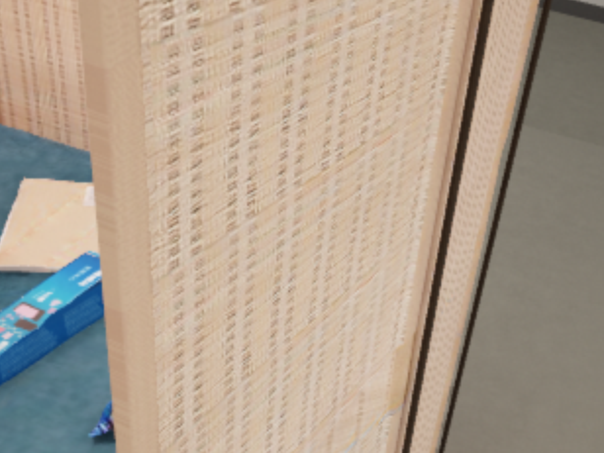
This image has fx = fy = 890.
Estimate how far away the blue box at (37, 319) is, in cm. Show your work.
True size ≈ 7.3 cm
Edge pixels: (21, 296), (56, 348)
Size in the image = √((56 - 21)² + (348 - 296)²) = 63 px
Depth = focal length × true size / size in the image = 890 × 7.3 / 63 = 103.1 cm
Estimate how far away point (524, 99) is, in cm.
150.6
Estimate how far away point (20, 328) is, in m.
1.017
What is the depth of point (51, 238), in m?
1.208
